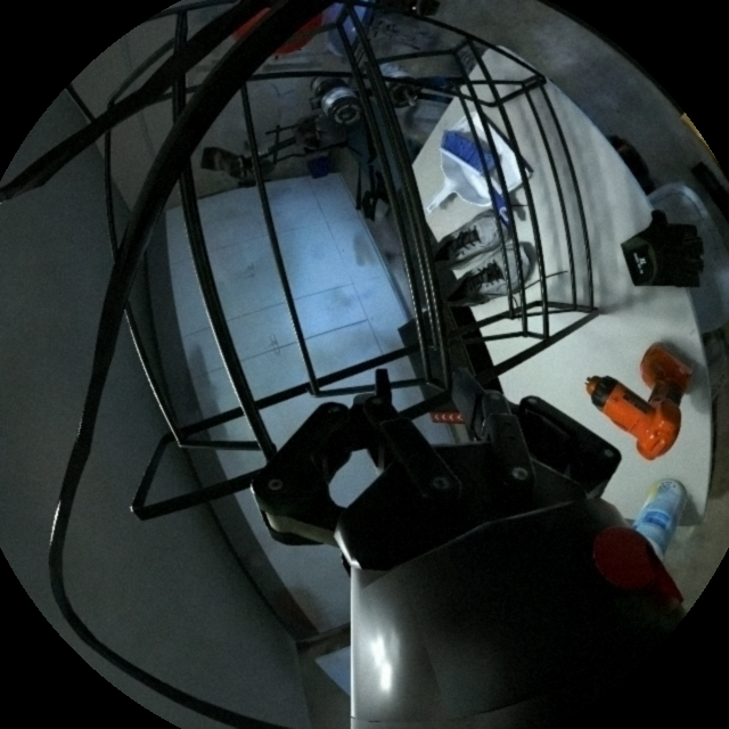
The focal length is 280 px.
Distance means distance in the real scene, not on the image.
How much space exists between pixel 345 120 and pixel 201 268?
96.2 centimetres

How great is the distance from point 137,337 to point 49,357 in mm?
1548

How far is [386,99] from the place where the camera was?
0.626 feet

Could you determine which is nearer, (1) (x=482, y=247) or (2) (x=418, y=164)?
(1) (x=482, y=247)

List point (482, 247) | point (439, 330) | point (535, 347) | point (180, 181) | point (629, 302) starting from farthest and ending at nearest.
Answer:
1. point (482, 247)
2. point (629, 302)
3. point (535, 347)
4. point (439, 330)
5. point (180, 181)

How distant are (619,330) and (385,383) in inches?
22.68

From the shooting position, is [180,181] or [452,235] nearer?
[180,181]

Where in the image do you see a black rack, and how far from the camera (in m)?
(224, 490), 0.212 m

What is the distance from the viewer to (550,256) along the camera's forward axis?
1.656ft

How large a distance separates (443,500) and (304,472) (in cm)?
4.3

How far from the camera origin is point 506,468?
0.07 m

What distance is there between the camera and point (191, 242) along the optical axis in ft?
0.55

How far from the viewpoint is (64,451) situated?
78.1 cm

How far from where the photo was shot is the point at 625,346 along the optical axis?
39.7 cm

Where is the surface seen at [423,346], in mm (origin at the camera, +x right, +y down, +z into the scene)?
(67, -20, 316)

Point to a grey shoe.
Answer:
(493, 275)

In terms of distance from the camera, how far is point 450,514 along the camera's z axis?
0.221 feet

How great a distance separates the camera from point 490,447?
9.4 centimetres

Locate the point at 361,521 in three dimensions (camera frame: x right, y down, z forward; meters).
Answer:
(-0.001, 0.042, 0.067)
